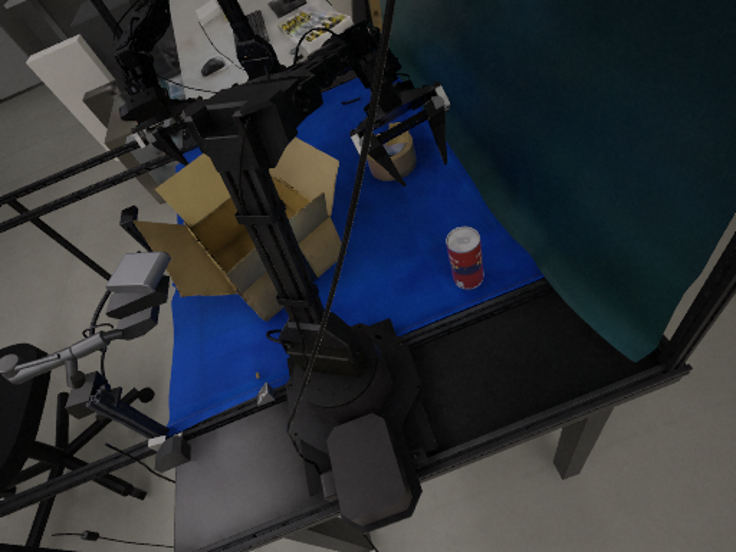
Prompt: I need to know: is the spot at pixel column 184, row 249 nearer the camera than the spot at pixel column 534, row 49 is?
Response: no

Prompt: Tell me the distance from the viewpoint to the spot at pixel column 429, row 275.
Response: Looks like 77.5 cm.

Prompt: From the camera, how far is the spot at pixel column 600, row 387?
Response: 59.0 cm or so.

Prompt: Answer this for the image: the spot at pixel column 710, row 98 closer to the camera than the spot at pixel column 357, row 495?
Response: yes

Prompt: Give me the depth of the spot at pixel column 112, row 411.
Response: That's 59.9 cm.

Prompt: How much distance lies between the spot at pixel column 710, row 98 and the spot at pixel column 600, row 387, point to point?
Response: They're about 39.1 cm apart.

